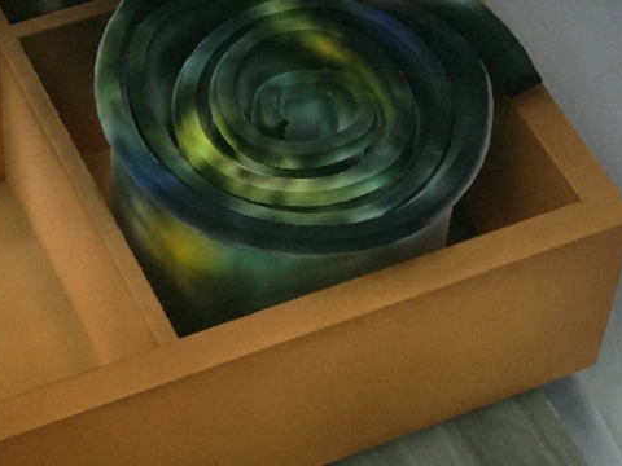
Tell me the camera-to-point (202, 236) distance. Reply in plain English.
42.2cm from the camera.
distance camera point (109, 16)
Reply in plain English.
The camera is 45.9cm from point (109, 16).
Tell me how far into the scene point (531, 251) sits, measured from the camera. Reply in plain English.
Roughly 42.5cm from the viewpoint.
